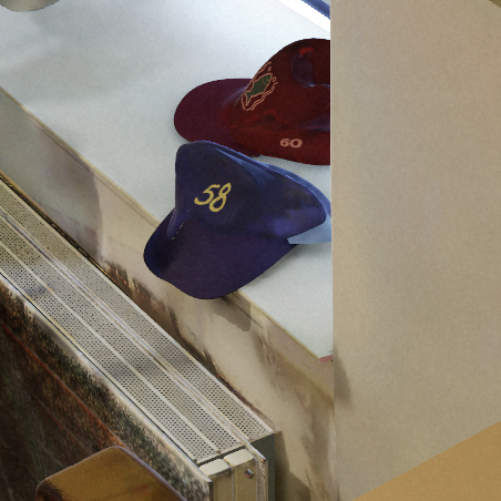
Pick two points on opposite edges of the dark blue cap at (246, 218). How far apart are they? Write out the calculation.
True size ~ 17.0 cm
Edges: (220, 296), (265, 163)
Size in the image = sqrt((265 - 220)**2 + (296 - 163)**2) = 140 px
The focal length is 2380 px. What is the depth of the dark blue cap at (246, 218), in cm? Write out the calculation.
Depth = focal length * true size / size in the image = 2380 * 17.0 / 140 = 289.0 cm
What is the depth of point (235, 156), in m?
2.76
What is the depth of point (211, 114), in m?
3.03
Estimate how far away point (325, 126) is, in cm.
293.6
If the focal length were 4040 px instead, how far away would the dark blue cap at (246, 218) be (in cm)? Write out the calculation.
Depth = focal length * true size / size in the image = 4040 * 17.0 / 140 = 490.6 cm
